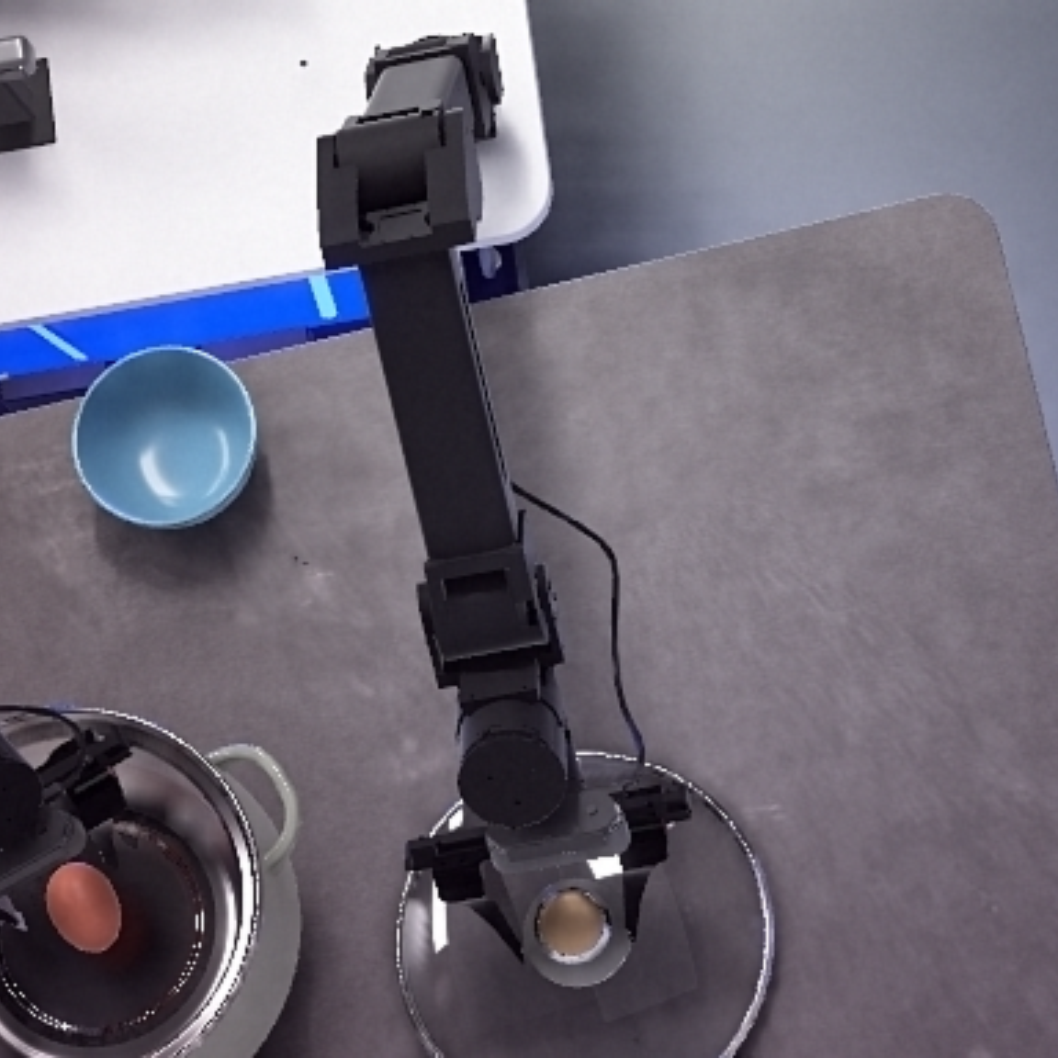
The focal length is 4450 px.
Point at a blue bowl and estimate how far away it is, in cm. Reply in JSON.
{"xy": [141, 433], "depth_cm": 285.4}
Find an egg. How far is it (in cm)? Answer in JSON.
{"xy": [73, 913], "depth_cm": 268.5}
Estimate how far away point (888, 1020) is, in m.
2.696
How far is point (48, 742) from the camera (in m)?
2.691
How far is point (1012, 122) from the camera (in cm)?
364.2
